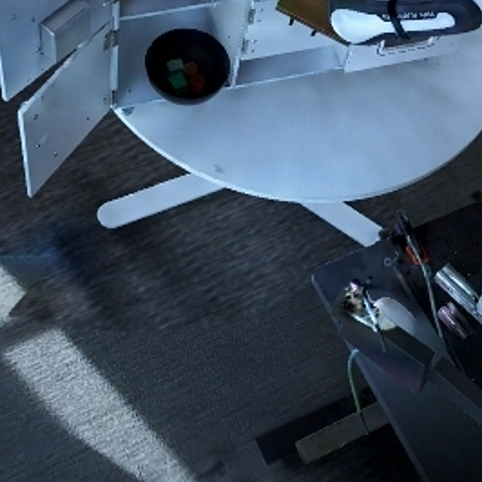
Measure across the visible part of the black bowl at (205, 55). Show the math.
Real span ≈ 16.9 cm
Edge pixels: (145, 67), (229, 67)
Apparent span = 229 − 145 = 84 px
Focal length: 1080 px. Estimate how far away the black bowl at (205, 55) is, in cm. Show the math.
Depth = focal length × real span / apparent span = 1080 × 16.9 / 84 = 217.3 cm
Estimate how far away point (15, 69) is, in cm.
175.6
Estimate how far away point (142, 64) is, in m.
2.215
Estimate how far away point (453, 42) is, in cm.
230.1
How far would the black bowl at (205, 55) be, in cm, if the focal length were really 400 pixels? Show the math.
Depth = focal length × real span / apparent span = 400 × 16.9 / 84 = 80.5 cm
